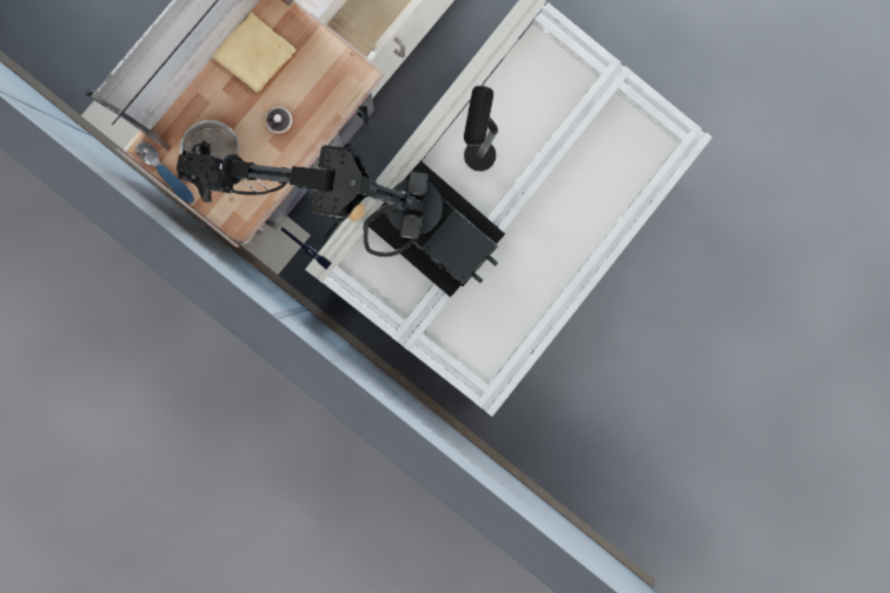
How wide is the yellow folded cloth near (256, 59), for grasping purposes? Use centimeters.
Around 10 cm.

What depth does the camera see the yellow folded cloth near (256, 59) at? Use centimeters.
Around 215 cm.

